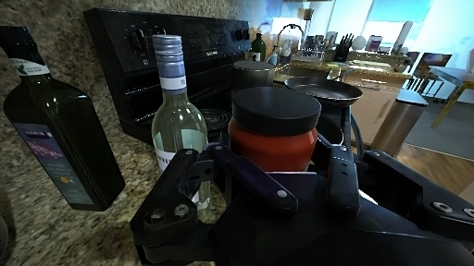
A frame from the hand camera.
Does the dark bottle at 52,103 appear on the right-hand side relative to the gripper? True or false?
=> false
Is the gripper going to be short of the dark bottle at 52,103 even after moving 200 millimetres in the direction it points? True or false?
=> false
